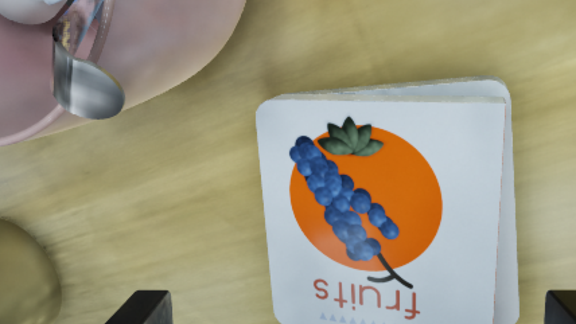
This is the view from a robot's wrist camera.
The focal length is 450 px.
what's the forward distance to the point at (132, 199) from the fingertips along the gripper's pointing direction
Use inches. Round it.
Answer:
5 in
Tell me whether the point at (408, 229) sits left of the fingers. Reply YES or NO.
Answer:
NO
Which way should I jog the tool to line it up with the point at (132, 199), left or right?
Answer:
Left
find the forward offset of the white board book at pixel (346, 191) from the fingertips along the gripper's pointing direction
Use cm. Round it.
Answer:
6 cm
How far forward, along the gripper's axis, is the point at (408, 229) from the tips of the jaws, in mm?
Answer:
56 mm
